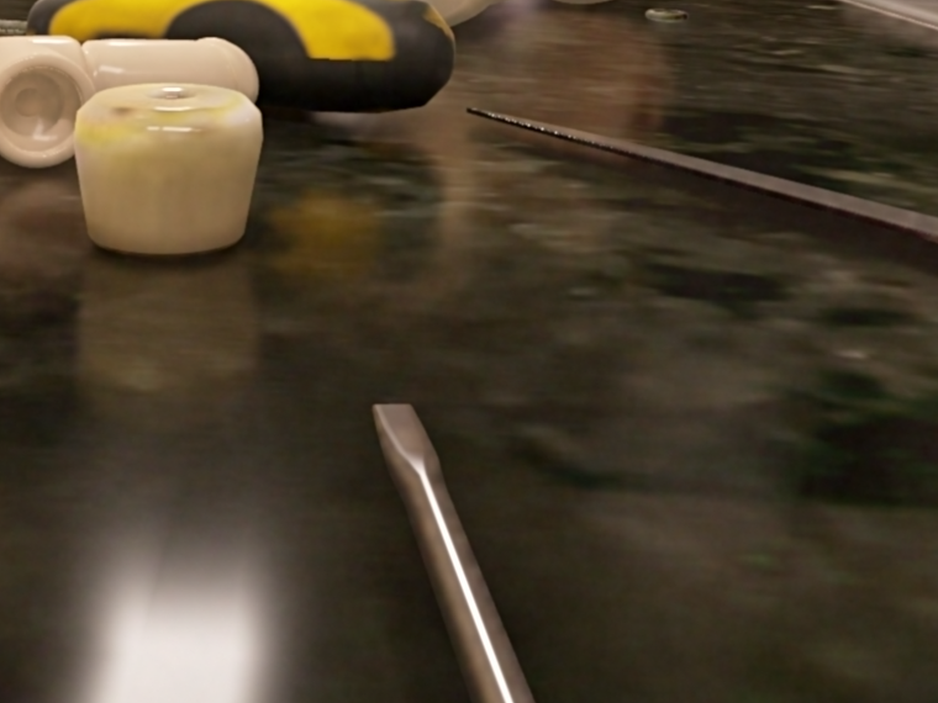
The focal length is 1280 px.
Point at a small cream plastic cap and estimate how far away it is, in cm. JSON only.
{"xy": [158, 152], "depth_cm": 14.1}
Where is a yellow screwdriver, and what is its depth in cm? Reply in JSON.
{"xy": [409, 460], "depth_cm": 8.4}
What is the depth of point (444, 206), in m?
0.175
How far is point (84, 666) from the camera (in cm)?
7.5
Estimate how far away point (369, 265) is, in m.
0.149
